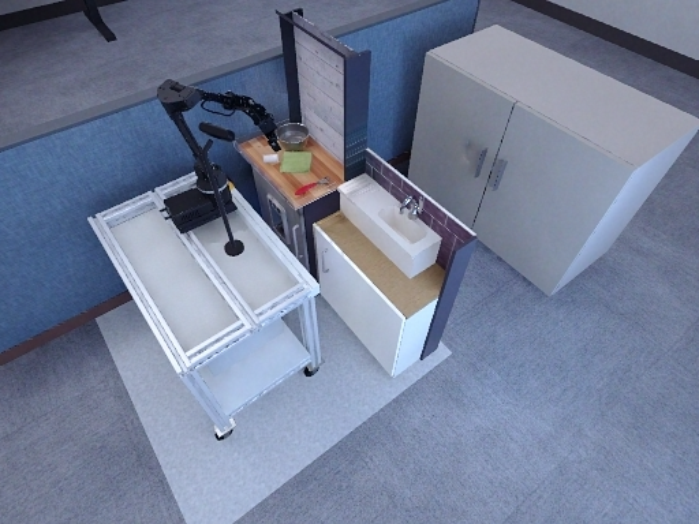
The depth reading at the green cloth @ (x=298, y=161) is 1.51m.
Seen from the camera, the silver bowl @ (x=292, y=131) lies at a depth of 1.60m.
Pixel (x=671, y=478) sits 1.41m from the camera.
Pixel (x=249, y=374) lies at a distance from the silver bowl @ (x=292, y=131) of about 0.89m.
